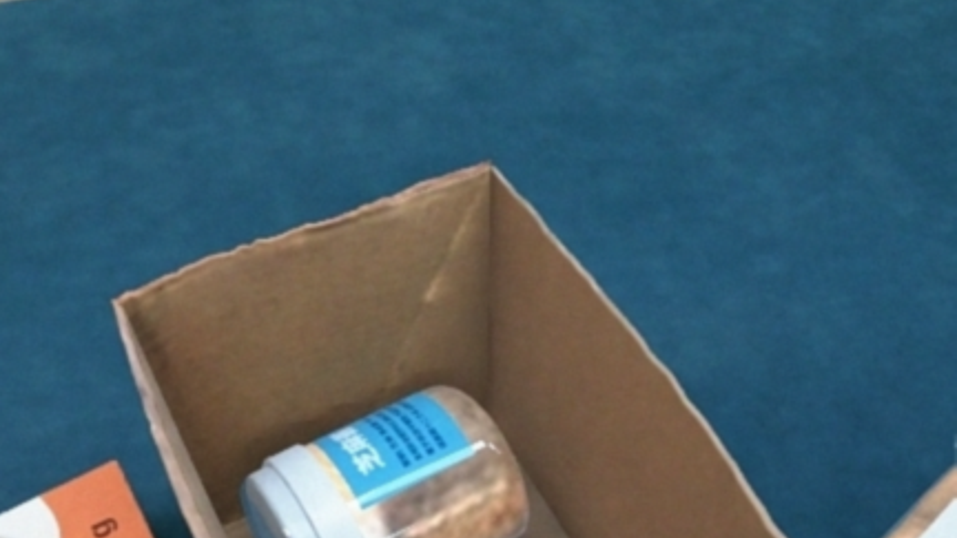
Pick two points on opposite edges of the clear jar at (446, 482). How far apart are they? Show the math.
Real size ≈ 6.2 cm
Edge pixels: (359, 526), (511, 450)
Apparent size = √((511 - 359)² + (526 - 450)²) = 170 px
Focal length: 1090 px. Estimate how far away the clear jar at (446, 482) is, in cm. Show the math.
Distance = focal length × real size / apparent size = 1090 × 6.2 / 170 = 39.8 cm
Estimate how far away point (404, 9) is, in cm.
64.8
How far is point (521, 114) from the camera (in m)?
0.595
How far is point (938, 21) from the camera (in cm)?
62.8
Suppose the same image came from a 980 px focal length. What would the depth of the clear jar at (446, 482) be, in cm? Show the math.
Distance = focal length × real size / apparent size = 980 × 6.2 / 170 = 35.7 cm
